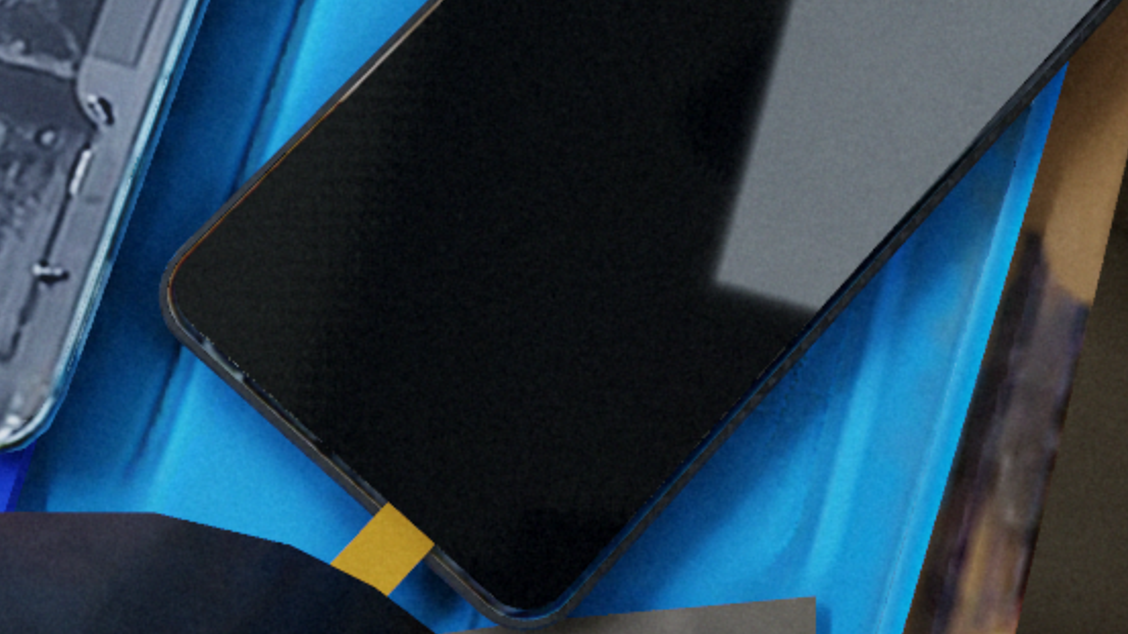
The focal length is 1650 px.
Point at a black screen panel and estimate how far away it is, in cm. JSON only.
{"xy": [741, 164], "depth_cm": 24.4}
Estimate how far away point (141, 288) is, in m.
0.247
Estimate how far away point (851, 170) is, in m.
0.245
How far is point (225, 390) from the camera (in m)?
0.245
